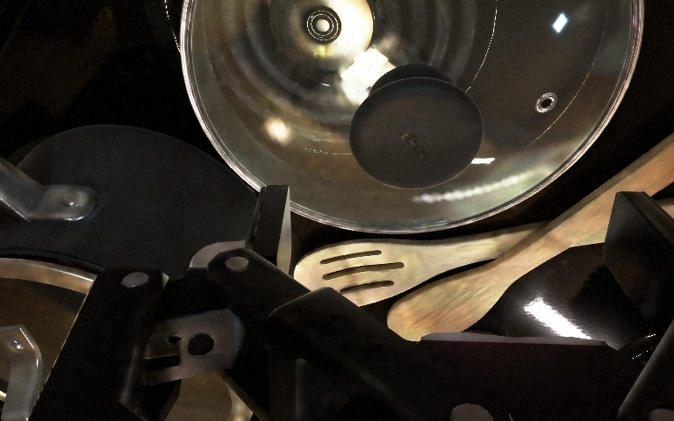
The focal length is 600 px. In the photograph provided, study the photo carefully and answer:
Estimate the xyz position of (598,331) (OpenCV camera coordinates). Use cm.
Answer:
(19.4, 9.0, 44.1)

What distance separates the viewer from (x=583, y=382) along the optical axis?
0.092m

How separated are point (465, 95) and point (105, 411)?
0.180 metres

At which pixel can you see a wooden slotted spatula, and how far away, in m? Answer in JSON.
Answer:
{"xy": [332, 258], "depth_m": 0.413}

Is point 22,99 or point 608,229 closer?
point 608,229

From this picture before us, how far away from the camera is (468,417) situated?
0.075 meters

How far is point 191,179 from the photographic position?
12.76 inches

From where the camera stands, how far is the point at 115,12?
0.312 m

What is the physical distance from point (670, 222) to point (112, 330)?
0.124 metres

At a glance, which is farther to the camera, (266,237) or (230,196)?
(230,196)

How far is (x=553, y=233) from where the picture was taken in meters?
0.359

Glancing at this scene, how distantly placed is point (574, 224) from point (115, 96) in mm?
279

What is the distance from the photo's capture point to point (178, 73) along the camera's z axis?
32.8cm

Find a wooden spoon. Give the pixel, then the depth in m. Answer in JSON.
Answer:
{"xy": [649, 171], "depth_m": 0.322}

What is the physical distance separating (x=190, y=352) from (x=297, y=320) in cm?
3.3

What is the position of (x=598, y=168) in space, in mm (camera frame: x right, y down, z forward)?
(151, -24, 345)

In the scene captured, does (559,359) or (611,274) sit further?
(611,274)

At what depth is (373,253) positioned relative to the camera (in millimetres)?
403

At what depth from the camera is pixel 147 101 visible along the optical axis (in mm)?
347
